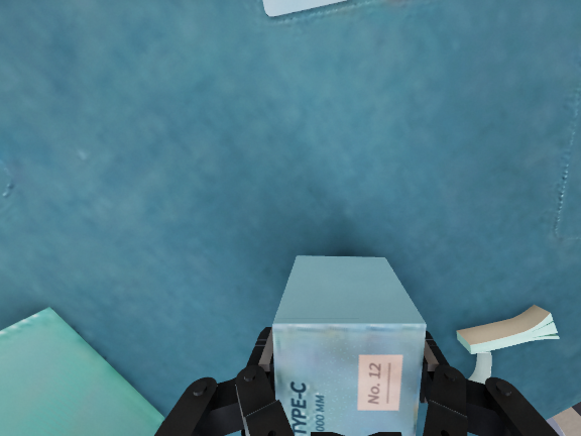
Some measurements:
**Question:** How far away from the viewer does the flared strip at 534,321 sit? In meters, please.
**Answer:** 0.166 m

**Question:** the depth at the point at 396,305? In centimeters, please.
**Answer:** 10.7 cm

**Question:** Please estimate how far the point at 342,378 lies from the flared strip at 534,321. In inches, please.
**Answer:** 8.1 in

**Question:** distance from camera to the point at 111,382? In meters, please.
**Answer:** 0.263 m

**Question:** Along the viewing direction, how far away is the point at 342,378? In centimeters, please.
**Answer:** 10.4 cm

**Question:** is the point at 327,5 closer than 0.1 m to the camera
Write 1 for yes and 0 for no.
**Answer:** 0

